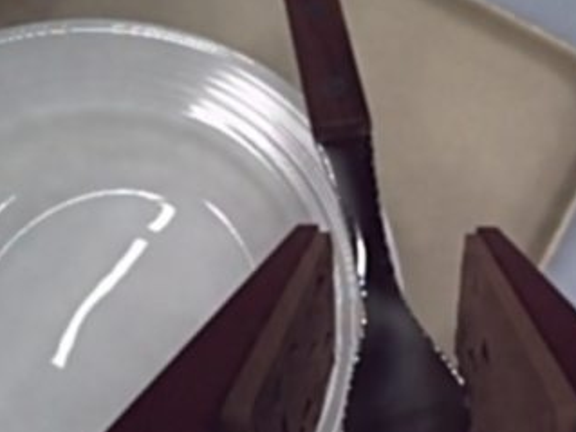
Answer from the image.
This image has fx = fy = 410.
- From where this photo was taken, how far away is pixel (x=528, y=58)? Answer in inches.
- around 6.6 in
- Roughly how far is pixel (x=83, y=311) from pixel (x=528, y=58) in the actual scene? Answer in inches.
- around 8.2 in
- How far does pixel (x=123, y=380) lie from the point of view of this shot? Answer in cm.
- around 16.7 cm
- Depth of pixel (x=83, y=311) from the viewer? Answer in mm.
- around 176 mm
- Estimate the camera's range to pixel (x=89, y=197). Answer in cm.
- around 18.9 cm
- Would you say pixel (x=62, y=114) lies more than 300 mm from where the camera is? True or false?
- false
